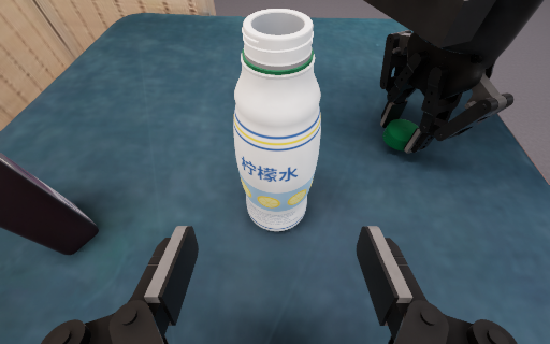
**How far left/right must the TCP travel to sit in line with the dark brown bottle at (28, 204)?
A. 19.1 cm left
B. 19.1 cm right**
A.

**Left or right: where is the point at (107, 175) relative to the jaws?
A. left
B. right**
A.

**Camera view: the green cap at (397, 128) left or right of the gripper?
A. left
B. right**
B.

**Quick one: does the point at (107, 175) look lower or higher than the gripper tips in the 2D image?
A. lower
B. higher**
B.

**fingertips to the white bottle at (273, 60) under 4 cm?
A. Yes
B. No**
B.

